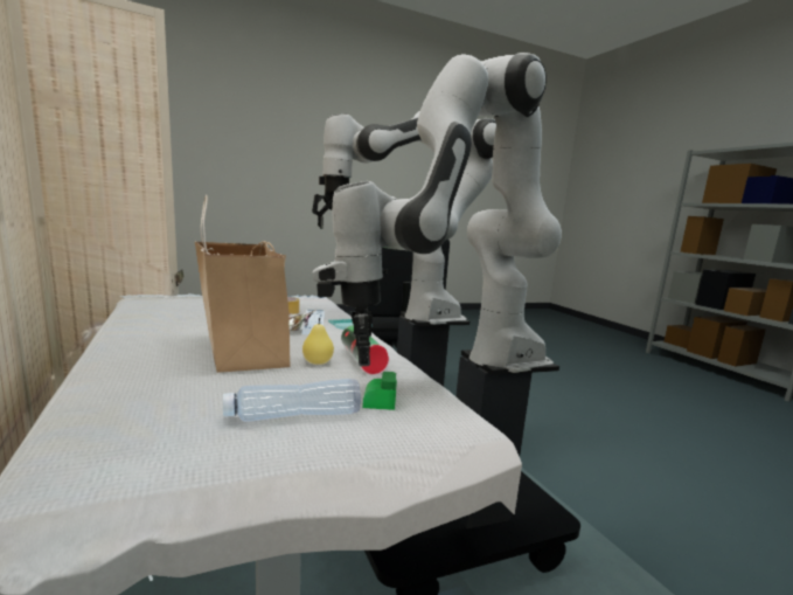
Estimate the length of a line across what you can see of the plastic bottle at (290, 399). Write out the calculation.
Real size ≈ 21.2 cm
Opposite edges: (233, 404), (360, 395)
Size in pixels = √((360 - 233)² + (404 - 395)²) = 127 px
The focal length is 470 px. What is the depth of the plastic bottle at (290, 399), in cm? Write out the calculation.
Depth = focal length · real size / size in pixels = 470 · 21.2 / 127 = 78.5 cm
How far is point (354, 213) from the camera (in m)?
0.83
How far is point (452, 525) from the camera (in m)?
1.47
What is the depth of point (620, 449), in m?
2.43
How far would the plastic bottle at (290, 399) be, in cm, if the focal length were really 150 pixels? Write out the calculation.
Depth = focal length · real size / size in pixels = 150 · 21.2 / 127 = 25.0 cm
